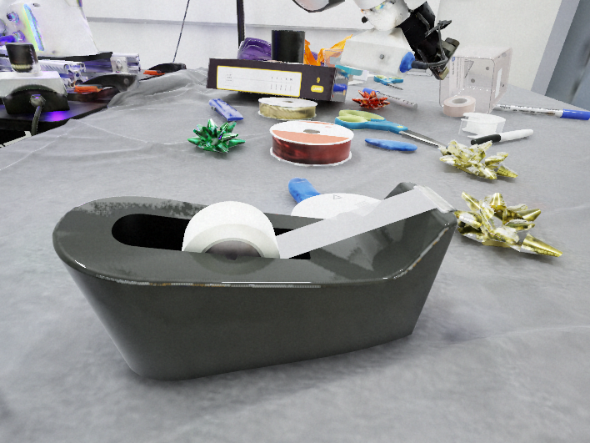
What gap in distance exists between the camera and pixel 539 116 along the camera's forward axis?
2.195ft

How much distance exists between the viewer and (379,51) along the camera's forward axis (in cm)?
51.6

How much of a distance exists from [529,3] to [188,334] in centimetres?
154.8

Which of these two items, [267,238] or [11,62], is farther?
[11,62]

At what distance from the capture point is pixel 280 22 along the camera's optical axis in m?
1.29

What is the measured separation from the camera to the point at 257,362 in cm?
15.4

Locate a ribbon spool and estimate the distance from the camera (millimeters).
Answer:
[312, 140], 379 millimeters

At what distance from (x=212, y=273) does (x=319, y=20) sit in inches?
54.25

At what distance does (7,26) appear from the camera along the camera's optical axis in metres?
0.66

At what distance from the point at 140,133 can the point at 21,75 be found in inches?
9.27

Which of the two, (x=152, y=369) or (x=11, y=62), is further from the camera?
(x=11, y=62)

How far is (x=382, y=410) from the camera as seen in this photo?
0.14 meters

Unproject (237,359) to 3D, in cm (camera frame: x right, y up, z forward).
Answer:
(-2.4, -5.9, 15.0)

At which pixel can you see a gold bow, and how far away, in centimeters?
(469, 164), 36.1 centimeters

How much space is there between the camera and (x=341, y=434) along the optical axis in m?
0.13

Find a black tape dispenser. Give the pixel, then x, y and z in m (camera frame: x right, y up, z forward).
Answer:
(163, 329), at (-0.048, -0.040, 0.129)

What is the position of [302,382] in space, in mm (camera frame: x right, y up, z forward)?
(3, -69, 151)

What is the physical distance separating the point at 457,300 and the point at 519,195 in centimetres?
19.6

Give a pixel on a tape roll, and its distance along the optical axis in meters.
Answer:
(460, 108), 0.615 meters

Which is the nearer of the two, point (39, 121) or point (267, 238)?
point (267, 238)

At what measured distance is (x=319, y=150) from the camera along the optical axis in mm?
374
